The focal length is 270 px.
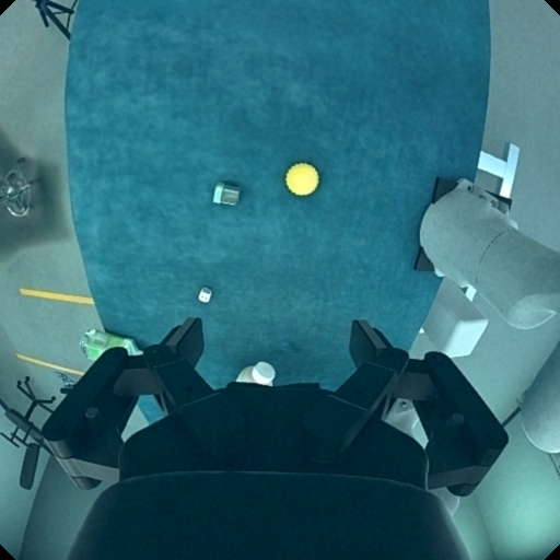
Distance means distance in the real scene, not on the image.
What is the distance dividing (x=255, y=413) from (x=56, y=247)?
1.684 meters

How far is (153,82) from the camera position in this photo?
27.1cm

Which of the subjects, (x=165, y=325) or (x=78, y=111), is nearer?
(x=78, y=111)

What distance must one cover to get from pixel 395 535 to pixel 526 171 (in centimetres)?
189.9

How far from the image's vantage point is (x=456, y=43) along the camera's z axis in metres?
0.234

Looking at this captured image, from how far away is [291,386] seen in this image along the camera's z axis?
86 millimetres

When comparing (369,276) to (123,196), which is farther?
(369,276)

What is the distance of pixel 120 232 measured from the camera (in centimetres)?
38.4

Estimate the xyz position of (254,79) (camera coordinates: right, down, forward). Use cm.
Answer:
(-3.4, -26.9, 28.4)

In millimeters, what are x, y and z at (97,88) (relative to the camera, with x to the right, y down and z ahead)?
(-275, -290, 259)

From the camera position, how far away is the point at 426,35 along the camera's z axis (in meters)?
0.236

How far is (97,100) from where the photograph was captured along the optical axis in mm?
269

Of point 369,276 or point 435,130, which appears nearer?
point 435,130

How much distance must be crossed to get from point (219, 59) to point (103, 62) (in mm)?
187

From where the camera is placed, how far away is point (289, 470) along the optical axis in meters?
0.050

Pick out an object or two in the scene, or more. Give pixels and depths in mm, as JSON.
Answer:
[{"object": "stool", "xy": [16, 193], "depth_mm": 809}, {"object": "yellow fluted dome", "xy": [302, 183], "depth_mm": 342}]

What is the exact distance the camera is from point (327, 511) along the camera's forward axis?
0.021 meters

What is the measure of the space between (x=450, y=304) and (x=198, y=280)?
56.0cm
